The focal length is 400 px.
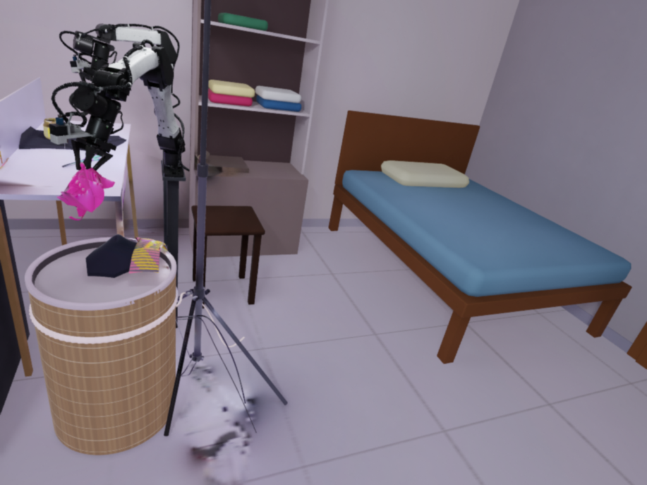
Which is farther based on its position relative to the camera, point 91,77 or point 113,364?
point 91,77

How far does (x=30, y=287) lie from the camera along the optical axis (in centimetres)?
107.9

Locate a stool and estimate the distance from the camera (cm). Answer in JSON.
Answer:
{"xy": [241, 221], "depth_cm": 201.7}

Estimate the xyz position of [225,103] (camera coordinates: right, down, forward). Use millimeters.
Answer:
(-550, -780, 2265)

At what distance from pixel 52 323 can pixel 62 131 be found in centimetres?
50.5

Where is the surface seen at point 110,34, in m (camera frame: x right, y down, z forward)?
(-0.861, -0.840, 1.632)

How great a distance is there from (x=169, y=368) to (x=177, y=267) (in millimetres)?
523

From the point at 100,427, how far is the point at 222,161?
1626 millimetres

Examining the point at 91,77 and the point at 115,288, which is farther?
the point at 91,77

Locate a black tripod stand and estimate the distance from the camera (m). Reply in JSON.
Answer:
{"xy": [201, 172], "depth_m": 1.316}

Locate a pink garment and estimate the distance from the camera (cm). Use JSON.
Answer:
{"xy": [90, 180], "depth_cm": 106.9}

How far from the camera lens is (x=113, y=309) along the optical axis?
1.08 metres

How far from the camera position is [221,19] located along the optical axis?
211.8 cm

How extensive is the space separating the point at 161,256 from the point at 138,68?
587 millimetres

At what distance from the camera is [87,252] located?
132.2cm

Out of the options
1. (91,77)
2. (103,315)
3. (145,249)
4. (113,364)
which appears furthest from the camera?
(91,77)

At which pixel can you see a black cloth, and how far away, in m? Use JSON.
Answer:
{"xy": [108, 261], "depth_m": 1.201}

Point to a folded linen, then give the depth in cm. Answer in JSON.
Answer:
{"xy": [264, 92], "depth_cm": 231.6}

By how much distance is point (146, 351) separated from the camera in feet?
3.98

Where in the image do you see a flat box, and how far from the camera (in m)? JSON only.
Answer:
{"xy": [225, 160], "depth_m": 2.513}

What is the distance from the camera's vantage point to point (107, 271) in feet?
3.86

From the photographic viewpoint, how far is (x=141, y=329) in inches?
45.68

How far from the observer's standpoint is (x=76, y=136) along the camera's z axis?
3.411 ft
